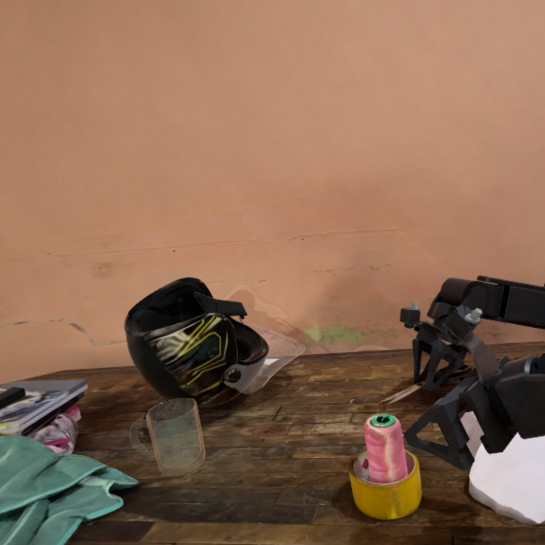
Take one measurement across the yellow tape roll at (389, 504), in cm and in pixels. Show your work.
Real size: about 9.0 cm
Opposite edges: (351, 486), (420, 479)
Apparent size = sqrt((420 - 351)^2 + (486 - 479)^2) = 69 px
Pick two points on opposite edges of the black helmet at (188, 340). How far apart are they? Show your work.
Real size: about 30.5 cm
Opposite edges: (135, 305), (259, 388)
Apparent size = sqrt((259 - 135)^2 + (388 - 305)^2) = 149 px
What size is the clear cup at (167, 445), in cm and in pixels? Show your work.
Real size: about 11.6 cm
Opposite edges: (160, 403), (173, 475)
Apparent size = sqrt((173 - 160)^2 + (475 - 403)^2) = 73 px
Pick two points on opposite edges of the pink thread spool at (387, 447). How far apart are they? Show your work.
Real size: about 4.7 cm
Opposite edges: (367, 450), (403, 446)
Apparent size = sqrt((403 - 367)^2 + (450 - 446)^2) = 36 px
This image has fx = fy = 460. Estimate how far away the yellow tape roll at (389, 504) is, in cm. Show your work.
Distance = focal length * real size / apparent size = 460 * 9.0 / 69 = 60.0 cm
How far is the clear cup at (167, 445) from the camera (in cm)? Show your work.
Distance = focal length * real size / apparent size = 460 * 11.6 / 73 = 73.1 cm
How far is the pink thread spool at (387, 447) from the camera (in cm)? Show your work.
Distance = focal length * real size / apparent size = 460 * 4.7 / 36 = 60.1 cm
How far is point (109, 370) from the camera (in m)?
1.276
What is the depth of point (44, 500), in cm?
66.6
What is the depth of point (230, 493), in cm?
67.8
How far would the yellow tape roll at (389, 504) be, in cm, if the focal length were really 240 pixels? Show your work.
Distance = focal length * real size / apparent size = 240 * 9.0 / 69 = 31.3 cm
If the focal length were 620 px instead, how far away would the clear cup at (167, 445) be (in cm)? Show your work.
Distance = focal length * real size / apparent size = 620 * 11.6 / 73 = 98.5 cm
